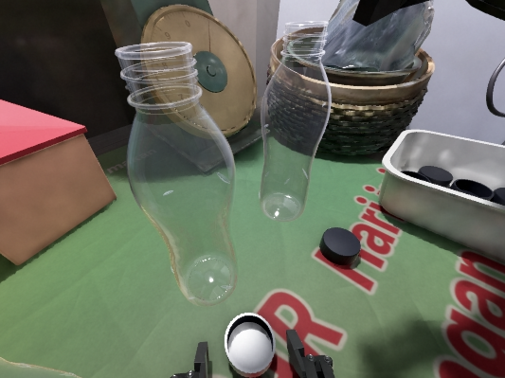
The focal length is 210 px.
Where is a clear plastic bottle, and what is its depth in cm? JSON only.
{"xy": [285, 164], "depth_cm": 22.5}
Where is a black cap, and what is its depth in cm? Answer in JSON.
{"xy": [345, 246], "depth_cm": 23.2}
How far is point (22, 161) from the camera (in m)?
0.226
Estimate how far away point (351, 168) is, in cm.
37.0
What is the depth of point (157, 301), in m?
0.214
